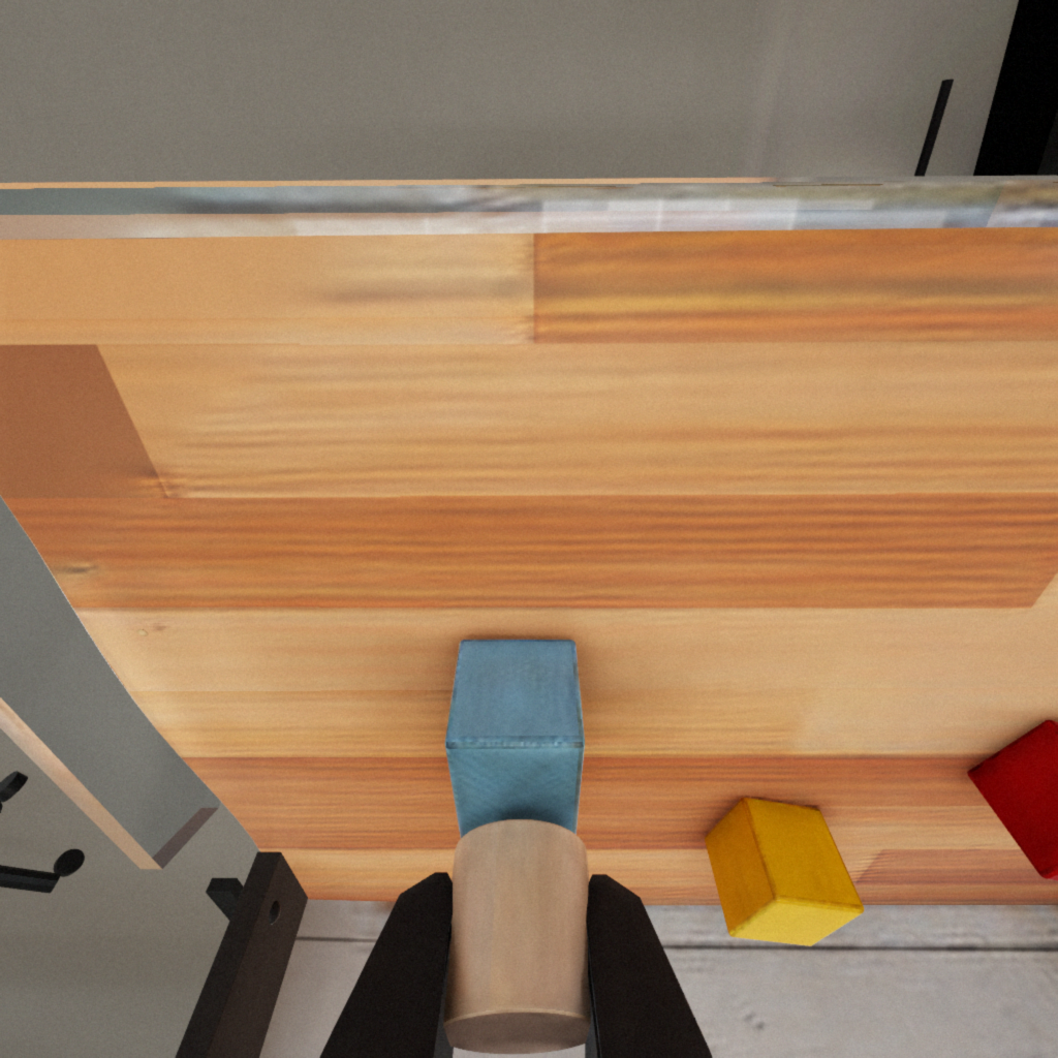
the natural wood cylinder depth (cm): 8.7
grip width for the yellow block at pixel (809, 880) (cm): 4.0
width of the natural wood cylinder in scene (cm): 2.5
